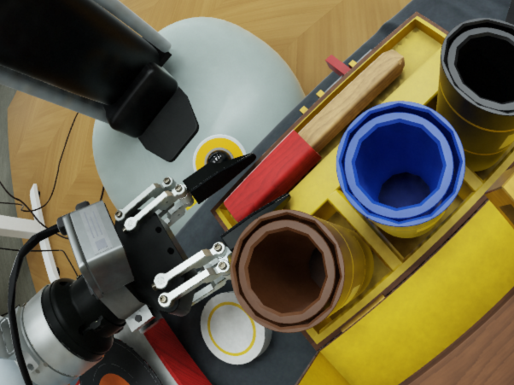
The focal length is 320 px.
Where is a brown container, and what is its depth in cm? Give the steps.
Pixel: (349, 247)
Edge pixels: (261, 216), (332, 314)
Size in the image = √((332 - 261)² + (314 - 216)²) = 121 px
Physical size ≈ 6.3 cm
Depth = focal length × physical size / size in the image = 320 × 6.3 / 121 = 16.7 cm
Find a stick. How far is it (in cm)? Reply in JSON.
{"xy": [361, 93], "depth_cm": 22.3}
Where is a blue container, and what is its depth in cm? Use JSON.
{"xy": [455, 182], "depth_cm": 13.7}
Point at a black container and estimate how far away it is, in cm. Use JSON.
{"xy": [485, 145], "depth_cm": 17.4}
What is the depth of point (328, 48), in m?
0.754
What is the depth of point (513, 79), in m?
0.156
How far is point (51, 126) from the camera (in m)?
1.198
